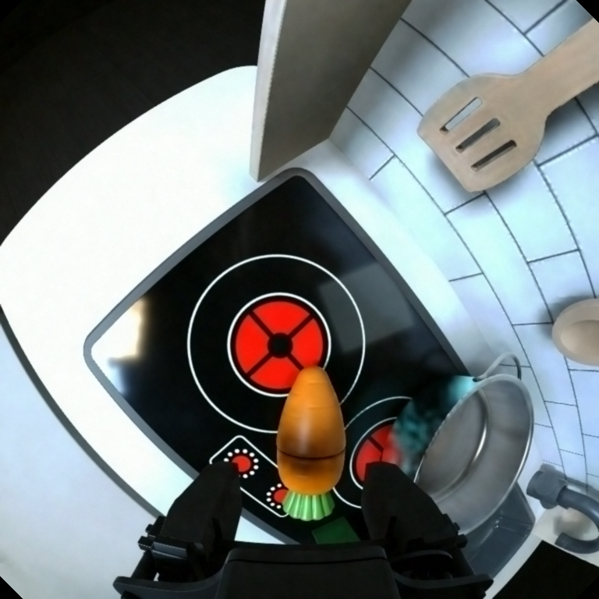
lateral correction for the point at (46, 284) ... left by 0.169 meters
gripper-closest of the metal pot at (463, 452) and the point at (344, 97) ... the metal pot
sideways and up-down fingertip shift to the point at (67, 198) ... left by 0.163 meters, up by 0.144 meters
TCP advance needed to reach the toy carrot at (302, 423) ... 0.029 meters
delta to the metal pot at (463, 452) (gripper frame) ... right by 0.137 meters, down by 0.057 meters, forward by 0.084 meters
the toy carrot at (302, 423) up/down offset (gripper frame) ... up by 0.015 meters
